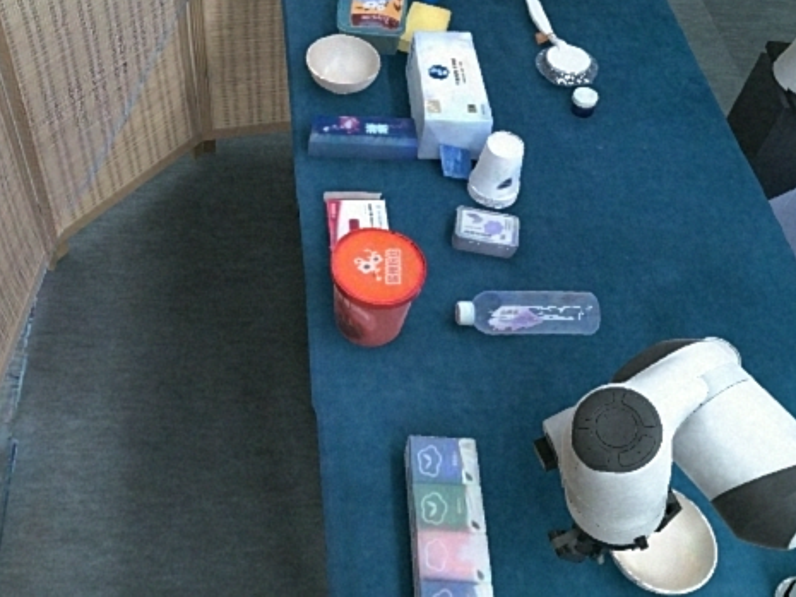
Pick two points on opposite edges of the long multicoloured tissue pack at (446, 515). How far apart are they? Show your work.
Physical size: about 8.2 cm
Edges: (409, 518), (484, 513)
Apparent size = sqrt((484 - 409)^2 + (518 - 513)^2) = 75 px
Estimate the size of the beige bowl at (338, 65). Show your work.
Physical size: about 11.8 cm
Edges: (306, 64), (379, 64)
Apparent size = 379 - 306 = 73 px
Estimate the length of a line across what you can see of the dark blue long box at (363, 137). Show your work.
Physical size: about 16.3 cm
Edges: (309, 136), (417, 139)
Apparent size = sqrt((417 - 309)^2 + (139 - 136)^2) = 108 px
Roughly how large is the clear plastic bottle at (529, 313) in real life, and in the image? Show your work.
Physical size: about 16.6 cm
Edges: (471, 313), (600, 313)
Apparent size = 600 - 471 = 129 px
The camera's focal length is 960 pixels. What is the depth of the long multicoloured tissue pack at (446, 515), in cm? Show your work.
Depth = focal length * physical size / apparent size = 960 * 8.2 / 75 = 105.0 cm
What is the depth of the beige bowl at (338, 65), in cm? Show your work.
Depth = focal length * physical size / apparent size = 960 * 11.8 / 73 = 155.2 cm
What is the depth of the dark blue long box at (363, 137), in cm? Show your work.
Depth = focal length * physical size / apparent size = 960 * 16.3 / 108 = 144.9 cm
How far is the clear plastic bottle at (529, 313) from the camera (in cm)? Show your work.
Depth = focal length * physical size / apparent size = 960 * 16.6 / 129 = 123.5 cm
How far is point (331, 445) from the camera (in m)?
1.157
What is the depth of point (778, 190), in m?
1.725
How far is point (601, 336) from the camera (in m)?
1.271
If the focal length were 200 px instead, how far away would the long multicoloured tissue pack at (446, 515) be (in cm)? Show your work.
Depth = focal length * physical size / apparent size = 200 * 8.2 / 75 = 21.9 cm
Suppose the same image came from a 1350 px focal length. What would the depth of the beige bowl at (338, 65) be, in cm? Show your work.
Depth = focal length * physical size / apparent size = 1350 * 11.8 / 73 = 218.2 cm
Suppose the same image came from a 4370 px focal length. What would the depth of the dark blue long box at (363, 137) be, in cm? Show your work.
Depth = focal length * physical size / apparent size = 4370 * 16.3 / 108 = 659.5 cm
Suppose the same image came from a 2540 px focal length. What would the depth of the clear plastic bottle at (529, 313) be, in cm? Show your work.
Depth = focal length * physical size / apparent size = 2540 * 16.6 / 129 = 326.9 cm
